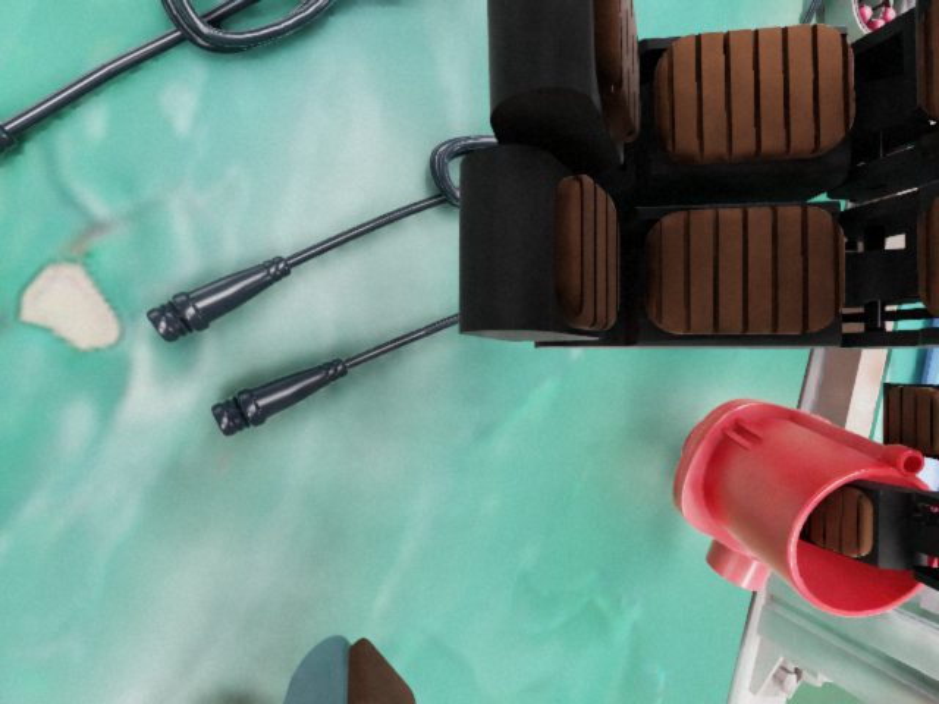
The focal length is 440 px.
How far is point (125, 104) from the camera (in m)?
0.13
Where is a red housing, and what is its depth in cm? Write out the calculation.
Pixel: (741, 489)
Edges: (784, 580), (830, 422)
Size in pixels = √((830 - 784)² + (580 - 422)²) = 165 px
Actual size ≈ 5.1 cm
Depth = focal length × actual size / size in pixels = 440 × 5.1 / 165 = 13.6 cm
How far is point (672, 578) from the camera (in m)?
0.21
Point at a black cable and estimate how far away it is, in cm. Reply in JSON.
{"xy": [107, 71], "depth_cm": 12.4}
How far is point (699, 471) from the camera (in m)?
0.16
